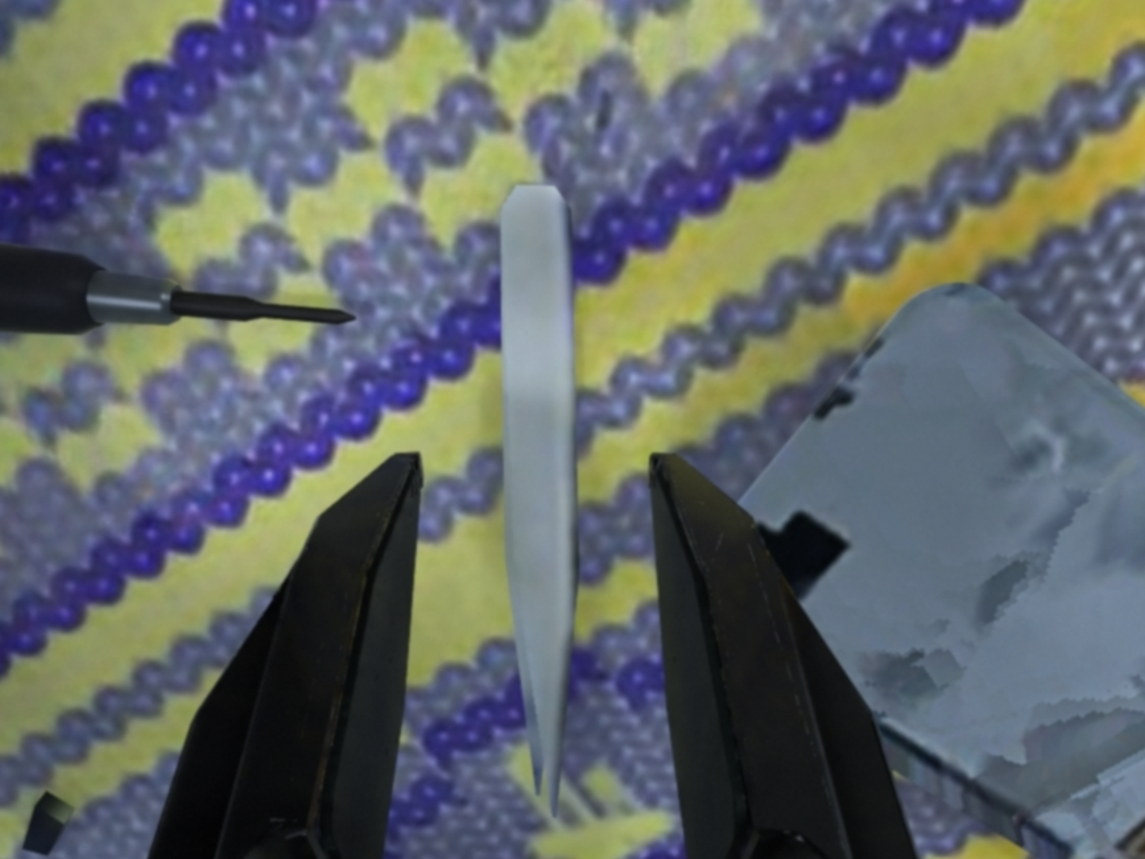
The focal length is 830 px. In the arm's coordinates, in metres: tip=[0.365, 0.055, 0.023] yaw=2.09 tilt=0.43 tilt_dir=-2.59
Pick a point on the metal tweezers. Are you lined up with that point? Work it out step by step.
Metal tweezers: at (541, 339)
Where the gripper would land: (538, 409)
Offset right in the image ≈ 0.001 m
Offset up in the image ≈ 0.011 m
Image right, in the arm's axes = (cos(yaw), sin(yaw)) = (cos(2.09), sin(2.09)) = (-0.496, 0.868)
Image up, in the arm's axes = (-sin(yaw), cos(yaw)) = (-0.868, -0.496)
Move = offset right × image right + offset up × image up = 0.001 × (-0.496, 0.868) + 0.011 × (-0.868, -0.496) = (-0.010, -0.005) m
New position = tip + move = (0.365, 0.055) + (-0.010, -0.005) = (0.355, 0.050) m
Distance to move = √((-0.010)² + (-0.005)²) = 0.011 m
Lined up (within 0.02 m)? 0.011 < 0.02, so yes
